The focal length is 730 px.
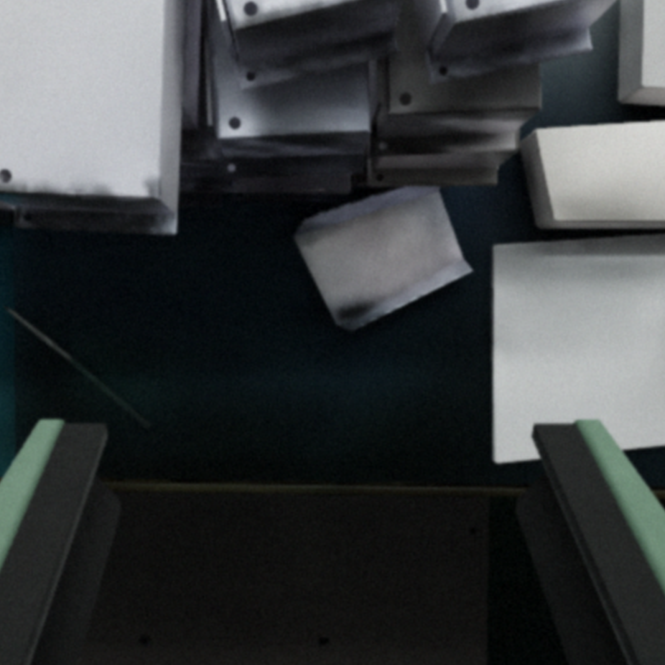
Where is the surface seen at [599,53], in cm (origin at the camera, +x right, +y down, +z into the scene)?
(13.2, -13.8, 37.4)

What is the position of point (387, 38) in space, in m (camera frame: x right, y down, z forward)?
(0.018, -0.095, 0.241)

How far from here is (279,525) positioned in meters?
0.757

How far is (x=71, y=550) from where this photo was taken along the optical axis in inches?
4.72

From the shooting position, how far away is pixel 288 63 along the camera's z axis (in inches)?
9.45

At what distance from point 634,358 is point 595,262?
0.170 feet

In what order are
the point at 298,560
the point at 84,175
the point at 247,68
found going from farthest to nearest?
1. the point at 298,560
2. the point at 247,68
3. the point at 84,175

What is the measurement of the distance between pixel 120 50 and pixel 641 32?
0.834 ft

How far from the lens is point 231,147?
0.830 ft

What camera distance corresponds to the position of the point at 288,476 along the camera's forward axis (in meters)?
0.372

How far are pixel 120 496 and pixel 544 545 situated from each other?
26.87 inches

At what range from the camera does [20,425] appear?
0.365m

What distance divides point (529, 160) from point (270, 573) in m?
0.541

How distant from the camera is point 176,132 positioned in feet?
0.766

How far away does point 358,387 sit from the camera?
1.221 feet

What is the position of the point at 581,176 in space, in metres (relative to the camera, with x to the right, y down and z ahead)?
(0.115, -0.072, 0.349)

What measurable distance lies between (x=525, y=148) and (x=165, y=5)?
0.690ft

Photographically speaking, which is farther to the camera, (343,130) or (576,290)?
(576,290)

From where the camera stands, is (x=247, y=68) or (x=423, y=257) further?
(x=423, y=257)

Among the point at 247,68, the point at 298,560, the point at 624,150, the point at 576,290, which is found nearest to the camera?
the point at 247,68

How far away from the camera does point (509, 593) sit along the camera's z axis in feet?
3.731

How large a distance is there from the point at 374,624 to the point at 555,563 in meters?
0.692
